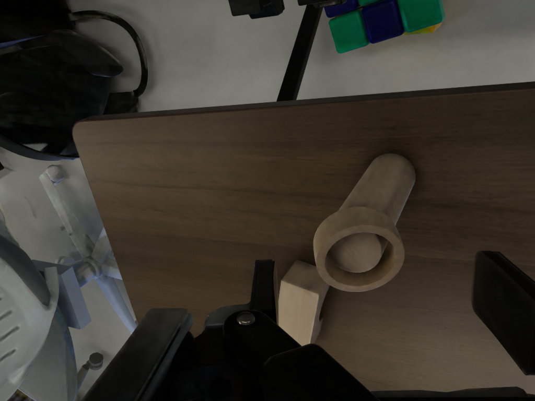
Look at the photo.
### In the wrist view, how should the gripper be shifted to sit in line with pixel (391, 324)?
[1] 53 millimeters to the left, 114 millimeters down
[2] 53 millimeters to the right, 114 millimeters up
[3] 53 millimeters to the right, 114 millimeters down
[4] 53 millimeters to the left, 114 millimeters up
3

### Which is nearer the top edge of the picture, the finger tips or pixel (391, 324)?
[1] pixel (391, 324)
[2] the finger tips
2

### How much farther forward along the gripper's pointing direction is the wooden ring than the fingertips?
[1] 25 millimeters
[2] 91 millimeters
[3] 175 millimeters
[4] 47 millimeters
4

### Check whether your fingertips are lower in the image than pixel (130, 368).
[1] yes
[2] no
2

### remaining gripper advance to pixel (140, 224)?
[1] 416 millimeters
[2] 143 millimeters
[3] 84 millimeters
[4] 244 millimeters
4

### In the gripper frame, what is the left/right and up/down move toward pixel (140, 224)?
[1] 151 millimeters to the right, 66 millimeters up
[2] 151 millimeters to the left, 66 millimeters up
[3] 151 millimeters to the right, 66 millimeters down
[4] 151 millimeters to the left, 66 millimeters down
4

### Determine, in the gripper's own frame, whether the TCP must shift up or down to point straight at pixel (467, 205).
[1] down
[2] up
1

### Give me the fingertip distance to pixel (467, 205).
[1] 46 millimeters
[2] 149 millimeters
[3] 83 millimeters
2

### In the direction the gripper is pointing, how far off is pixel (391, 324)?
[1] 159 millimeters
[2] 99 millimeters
1

